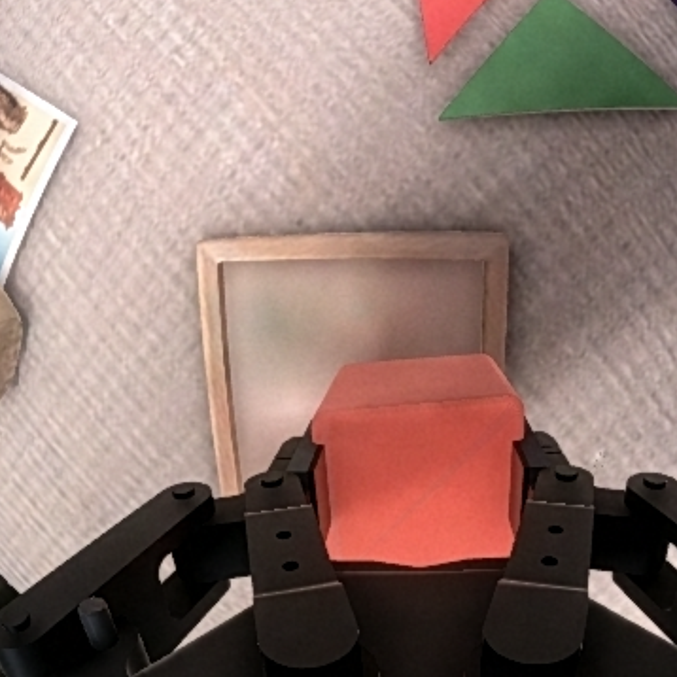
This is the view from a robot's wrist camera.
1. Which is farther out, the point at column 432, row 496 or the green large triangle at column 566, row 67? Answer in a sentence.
The green large triangle at column 566, row 67 sits farther back.
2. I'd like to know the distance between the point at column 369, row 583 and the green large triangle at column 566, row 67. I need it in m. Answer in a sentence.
I get 0.192 metres.
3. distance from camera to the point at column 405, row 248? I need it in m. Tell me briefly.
0.205 metres or so.
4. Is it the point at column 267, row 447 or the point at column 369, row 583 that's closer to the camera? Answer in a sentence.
I'd say the point at column 369, row 583.
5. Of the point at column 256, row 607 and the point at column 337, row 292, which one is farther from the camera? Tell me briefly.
Looks like the point at column 337, row 292.
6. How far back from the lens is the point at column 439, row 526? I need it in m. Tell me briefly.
About 0.138 metres.
